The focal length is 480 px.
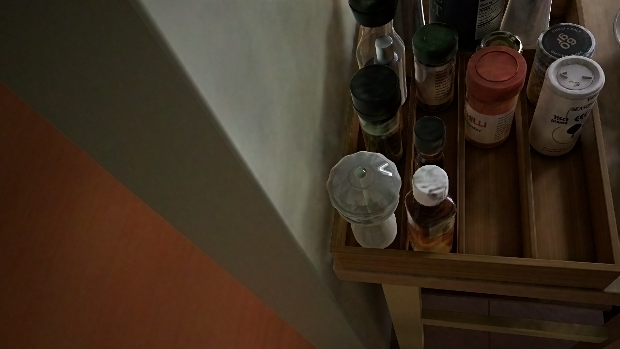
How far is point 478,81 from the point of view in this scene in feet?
1.528

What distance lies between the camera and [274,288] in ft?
1.852

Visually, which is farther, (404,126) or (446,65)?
(404,126)

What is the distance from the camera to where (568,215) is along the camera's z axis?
0.498 meters

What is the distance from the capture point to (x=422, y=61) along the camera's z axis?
518 millimetres

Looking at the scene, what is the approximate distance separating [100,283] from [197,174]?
152.1 cm

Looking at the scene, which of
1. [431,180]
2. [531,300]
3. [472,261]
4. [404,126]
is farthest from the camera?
[531,300]

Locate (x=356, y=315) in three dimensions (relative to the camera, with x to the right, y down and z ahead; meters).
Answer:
(0.071, 0.218, 0.745)

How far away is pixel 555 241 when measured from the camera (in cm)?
48.8

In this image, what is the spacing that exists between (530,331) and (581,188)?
0.572 m

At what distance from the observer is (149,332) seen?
4.994ft

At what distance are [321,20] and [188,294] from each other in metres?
1.278

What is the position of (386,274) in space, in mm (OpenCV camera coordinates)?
(82, 108, 521)

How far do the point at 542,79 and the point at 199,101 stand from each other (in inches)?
16.70

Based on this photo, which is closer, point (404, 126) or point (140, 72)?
point (140, 72)

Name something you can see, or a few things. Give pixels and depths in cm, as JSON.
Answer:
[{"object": "herb jar", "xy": [434, 85], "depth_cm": 54.7}, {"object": "dark sauce bottle", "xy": [433, 139], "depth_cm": 40.4}, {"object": "white shaker", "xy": [583, 74], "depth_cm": 45.1}, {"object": "clear grinder", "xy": [353, 180], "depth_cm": 42.6}]

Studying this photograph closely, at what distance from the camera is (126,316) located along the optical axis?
1566 mm

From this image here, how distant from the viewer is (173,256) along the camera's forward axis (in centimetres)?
163.4
